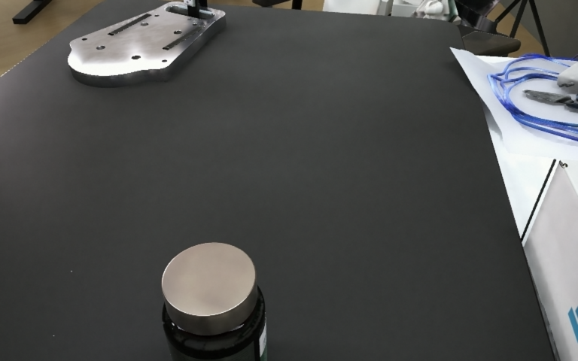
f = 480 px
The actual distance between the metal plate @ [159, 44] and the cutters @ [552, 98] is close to 60.0 centimeters.
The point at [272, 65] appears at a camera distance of 74.8 centimeters.
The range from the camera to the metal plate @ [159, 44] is 74.9 centimeters.
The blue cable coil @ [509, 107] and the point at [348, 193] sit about 32.1 centimeters from each other.
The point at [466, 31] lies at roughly 148.5 centimeters from the camera.
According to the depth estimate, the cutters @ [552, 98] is 71.6 centimeters from the camera.
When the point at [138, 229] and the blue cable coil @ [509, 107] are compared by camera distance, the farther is the blue cable coil @ [509, 107].
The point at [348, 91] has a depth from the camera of 68.8 centimeters.
